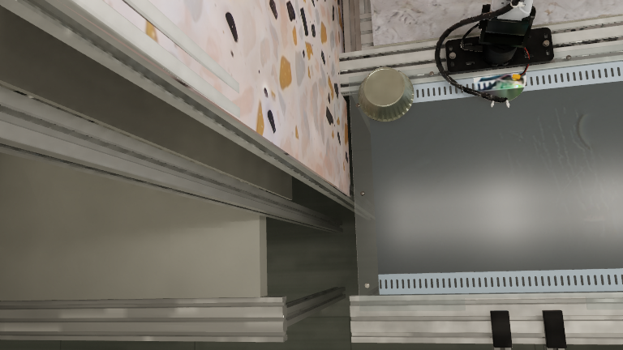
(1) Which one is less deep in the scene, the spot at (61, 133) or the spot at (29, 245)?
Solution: The spot at (61, 133)
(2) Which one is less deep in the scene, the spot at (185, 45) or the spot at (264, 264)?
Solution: The spot at (185, 45)
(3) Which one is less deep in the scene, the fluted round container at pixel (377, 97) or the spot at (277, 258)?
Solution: The fluted round container at pixel (377, 97)
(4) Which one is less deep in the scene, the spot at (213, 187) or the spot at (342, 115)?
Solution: The spot at (213, 187)
